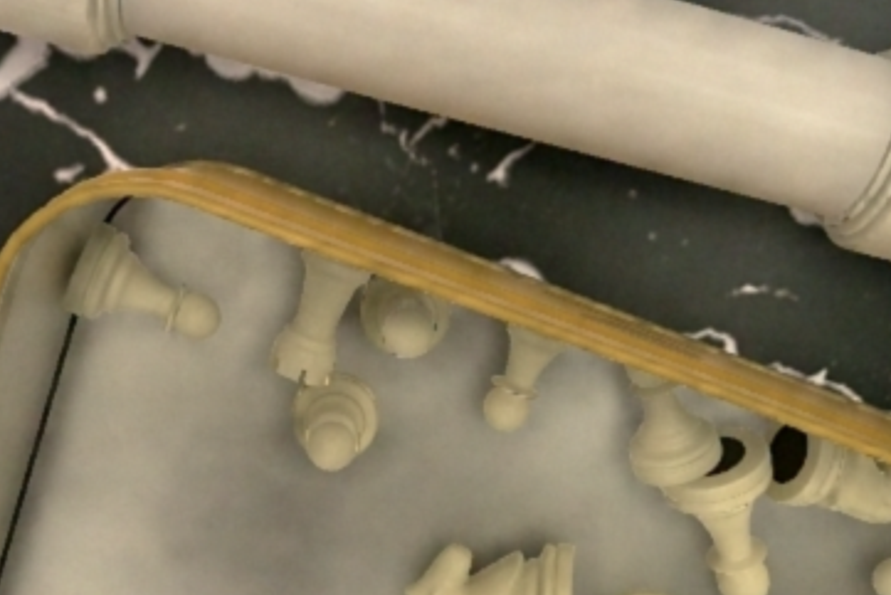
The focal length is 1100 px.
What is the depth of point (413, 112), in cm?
19.1
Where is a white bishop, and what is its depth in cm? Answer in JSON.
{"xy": [731, 514], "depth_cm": 19.3}
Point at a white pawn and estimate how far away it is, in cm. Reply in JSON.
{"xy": [319, 418], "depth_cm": 18.4}
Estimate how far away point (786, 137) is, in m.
0.165
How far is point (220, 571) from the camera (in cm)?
21.0
